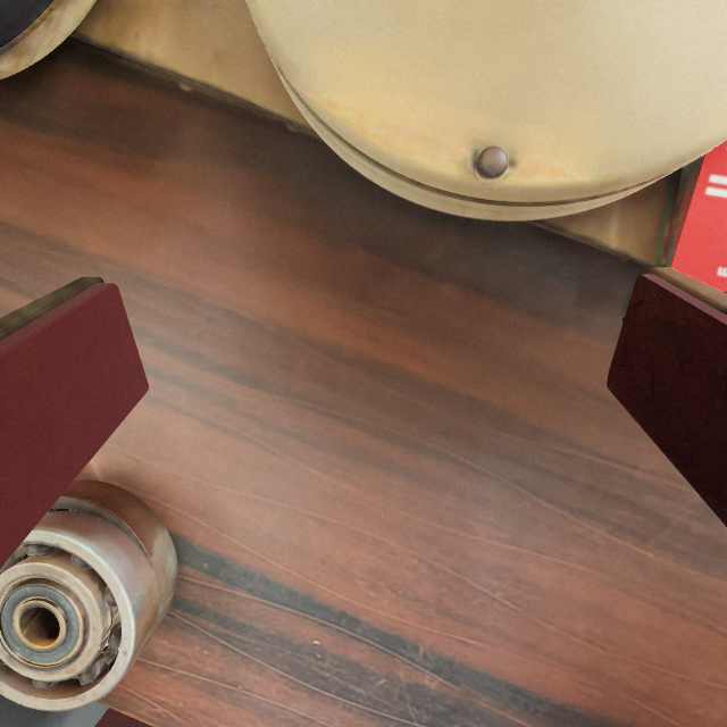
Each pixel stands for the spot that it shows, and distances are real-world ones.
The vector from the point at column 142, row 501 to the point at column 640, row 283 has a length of 8.0 inches.
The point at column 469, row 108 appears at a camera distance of 4.5 inches.
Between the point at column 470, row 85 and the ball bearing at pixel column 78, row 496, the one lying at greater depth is the ball bearing at pixel column 78, row 496.
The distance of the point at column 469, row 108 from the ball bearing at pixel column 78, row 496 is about 7.8 inches.
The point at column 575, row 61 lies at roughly 4.3 inches from the camera.
